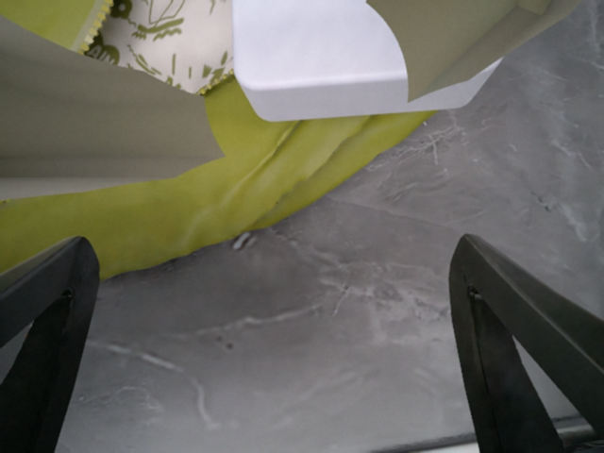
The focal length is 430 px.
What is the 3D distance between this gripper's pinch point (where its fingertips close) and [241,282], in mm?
151

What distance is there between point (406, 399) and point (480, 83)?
0.171 metres

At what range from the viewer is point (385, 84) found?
129 mm

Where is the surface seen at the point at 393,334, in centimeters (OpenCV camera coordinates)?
(5.1, 6.1, 24.3)

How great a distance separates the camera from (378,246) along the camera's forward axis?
0.255 m

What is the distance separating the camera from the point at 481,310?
0.100 meters

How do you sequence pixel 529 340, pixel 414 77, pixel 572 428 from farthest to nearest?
1. pixel 572 428
2. pixel 529 340
3. pixel 414 77

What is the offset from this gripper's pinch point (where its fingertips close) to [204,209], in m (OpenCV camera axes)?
(-0.047, -0.018, 0.131)

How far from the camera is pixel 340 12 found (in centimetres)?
12.8

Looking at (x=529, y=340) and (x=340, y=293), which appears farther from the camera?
(x=340, y=293)

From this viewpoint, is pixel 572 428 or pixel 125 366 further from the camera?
pixel 125 366

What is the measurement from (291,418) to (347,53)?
0.191 m

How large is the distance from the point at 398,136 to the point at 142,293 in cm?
18.1

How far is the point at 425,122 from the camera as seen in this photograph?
0.273 m

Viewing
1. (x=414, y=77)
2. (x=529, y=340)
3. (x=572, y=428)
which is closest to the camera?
(x=414, y=77)

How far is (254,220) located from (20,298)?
16.6 centimetres

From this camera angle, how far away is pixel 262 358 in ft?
0.802

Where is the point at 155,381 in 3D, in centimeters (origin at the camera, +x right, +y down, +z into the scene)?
(-8.3, 8.8, 24.5)

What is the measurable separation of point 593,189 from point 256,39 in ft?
0.743

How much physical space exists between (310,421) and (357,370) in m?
0.037

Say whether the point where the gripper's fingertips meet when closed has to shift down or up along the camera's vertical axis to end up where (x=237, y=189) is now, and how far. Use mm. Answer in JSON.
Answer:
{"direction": "up", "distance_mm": 28}

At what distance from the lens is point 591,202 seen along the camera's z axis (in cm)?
25.3

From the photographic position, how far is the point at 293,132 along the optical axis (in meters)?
0.228

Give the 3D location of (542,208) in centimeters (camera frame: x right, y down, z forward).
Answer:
(14.1, -1.1, 25.4)

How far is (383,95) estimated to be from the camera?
0.453 ft

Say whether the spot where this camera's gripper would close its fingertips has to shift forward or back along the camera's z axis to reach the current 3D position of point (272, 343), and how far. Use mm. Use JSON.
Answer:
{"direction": "forward", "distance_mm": 137}

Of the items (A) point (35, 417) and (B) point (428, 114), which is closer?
(A) point (35, 417)
